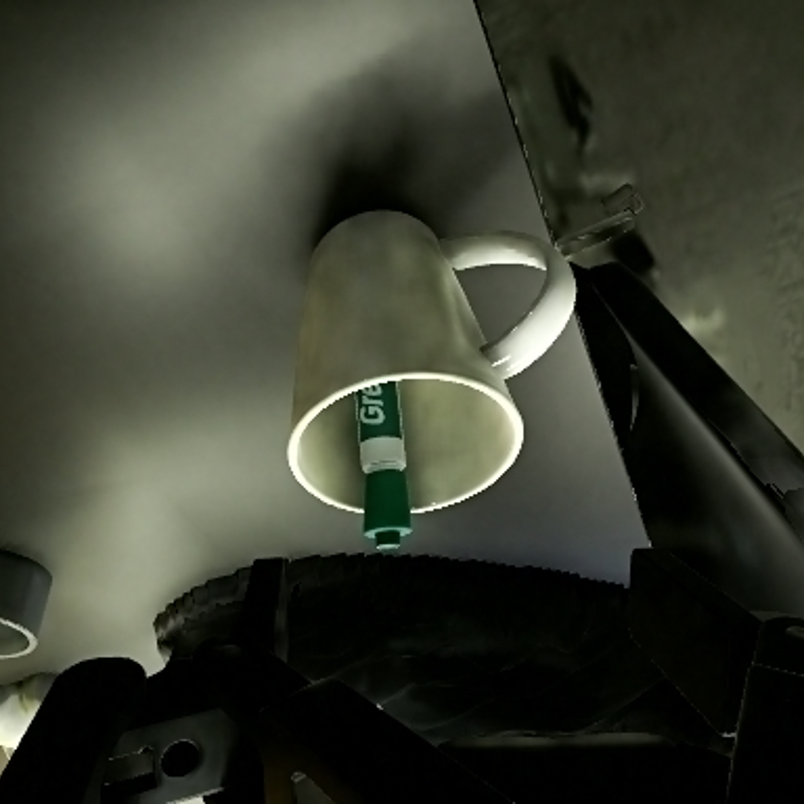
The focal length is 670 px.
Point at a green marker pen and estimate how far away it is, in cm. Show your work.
Pixel: (371, 434)
Edges: (358, 429), (401, 424)
Apparent span = √((401 − 358)² + (429 − 424)²) = 43 px
True span ≈ 1.7 cm
Depth = focal length × true span ÷ apparent span = 670 × 1.7 ÷ 43 = 26.5 cm
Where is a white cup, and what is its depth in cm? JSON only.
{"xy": [373, 333], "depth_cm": 22.1}
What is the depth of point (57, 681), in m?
0.10
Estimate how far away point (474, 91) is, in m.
0.25
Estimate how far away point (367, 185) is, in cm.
27.7
